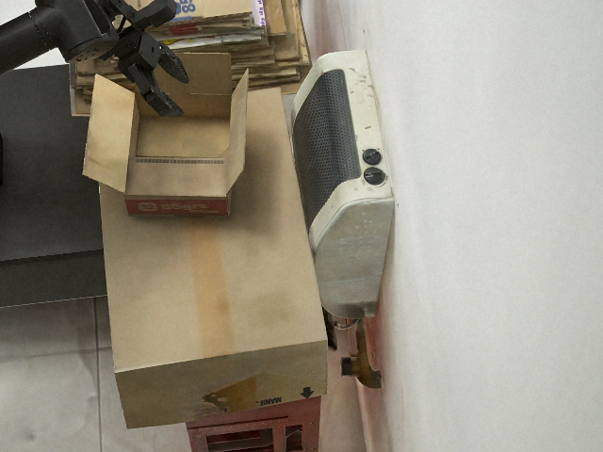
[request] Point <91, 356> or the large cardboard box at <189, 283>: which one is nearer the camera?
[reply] That would be the large cardboard box at <189, 283>.
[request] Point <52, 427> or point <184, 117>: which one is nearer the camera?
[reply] That would be point <184, 117>.
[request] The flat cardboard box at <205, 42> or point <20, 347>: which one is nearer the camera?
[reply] That would be the flat cardboard box at <205, 42>.
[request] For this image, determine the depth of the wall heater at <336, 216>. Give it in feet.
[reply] Looks like 7.3 feet.
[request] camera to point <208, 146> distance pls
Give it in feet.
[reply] It's about 8.0 feet away.
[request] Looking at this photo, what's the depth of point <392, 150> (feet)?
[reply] The camera is 7.1 feet from point <392, 150>.
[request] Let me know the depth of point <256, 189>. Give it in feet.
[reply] Roughly 7.8 feet from the viewpoint.
